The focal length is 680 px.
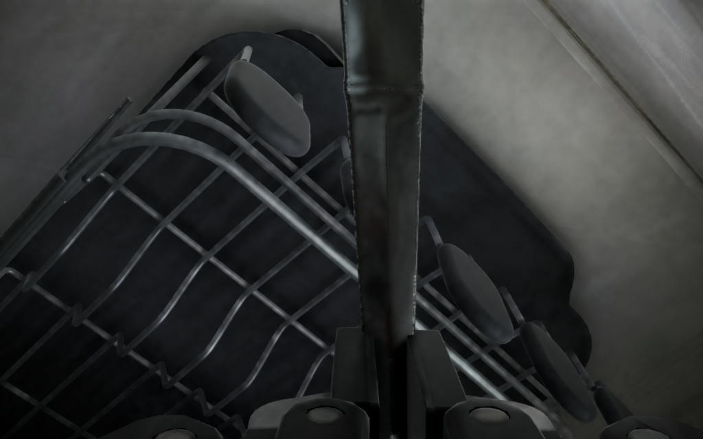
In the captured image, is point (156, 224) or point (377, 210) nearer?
point (377, 210)

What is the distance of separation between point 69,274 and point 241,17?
19.2 cm

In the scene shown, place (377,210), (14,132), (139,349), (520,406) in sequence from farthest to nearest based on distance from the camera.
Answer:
(139,349) → (14,132) → (377,210) → (520,406)

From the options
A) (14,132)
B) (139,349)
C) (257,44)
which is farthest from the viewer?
(139,349)

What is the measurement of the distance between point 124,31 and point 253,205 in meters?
0.115

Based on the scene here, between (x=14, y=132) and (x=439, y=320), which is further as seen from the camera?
(x=14, y=132)

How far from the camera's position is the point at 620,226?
0.408m

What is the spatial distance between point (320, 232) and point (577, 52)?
0.535 ft

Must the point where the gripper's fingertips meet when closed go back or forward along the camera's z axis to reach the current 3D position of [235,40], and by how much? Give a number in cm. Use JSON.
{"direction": "forward", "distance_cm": 19.6}

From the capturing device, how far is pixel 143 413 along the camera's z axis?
48.0cm

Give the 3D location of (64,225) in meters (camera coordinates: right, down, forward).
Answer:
(-0.166, 0.003, 0.395)

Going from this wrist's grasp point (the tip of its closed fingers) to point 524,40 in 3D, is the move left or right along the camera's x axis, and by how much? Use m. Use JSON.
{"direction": "right", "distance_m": 0.082}

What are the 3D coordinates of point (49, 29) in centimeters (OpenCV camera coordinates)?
(-16.1, -10.1, 36.4)

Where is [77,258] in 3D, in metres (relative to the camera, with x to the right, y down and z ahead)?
(-0.165, 0.024, 0.414)

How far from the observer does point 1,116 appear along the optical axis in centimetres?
39.2

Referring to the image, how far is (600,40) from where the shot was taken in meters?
0.339

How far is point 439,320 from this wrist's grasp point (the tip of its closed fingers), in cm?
20.8

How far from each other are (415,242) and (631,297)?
0.347 meters

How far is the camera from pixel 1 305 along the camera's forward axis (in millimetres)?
396

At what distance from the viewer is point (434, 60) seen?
0.362 meters

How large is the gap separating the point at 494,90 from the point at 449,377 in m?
0.284

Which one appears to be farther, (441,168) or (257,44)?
(441,168)

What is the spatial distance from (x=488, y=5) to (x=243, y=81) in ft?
0.523

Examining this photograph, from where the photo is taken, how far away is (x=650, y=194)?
39.6cm

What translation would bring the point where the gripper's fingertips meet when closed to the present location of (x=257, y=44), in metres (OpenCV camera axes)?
(-0.053, -0.117, 0.197)

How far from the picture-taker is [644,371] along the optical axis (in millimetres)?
465

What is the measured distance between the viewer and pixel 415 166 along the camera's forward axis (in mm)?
135
